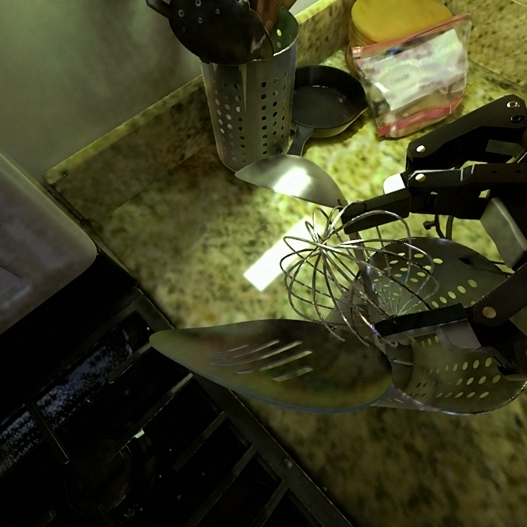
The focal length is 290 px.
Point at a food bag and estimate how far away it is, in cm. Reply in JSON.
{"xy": [410, 92], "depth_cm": 46.9}
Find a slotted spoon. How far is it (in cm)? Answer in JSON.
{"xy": [337, 385], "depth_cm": 13.0}
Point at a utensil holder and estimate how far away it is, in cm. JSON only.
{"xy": [230, 151], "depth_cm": 44.0}
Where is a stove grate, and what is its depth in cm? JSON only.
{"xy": [312, 501], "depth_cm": 28.8}
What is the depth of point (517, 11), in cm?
50.1
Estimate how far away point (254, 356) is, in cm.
15.4
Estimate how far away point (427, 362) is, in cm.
32.4
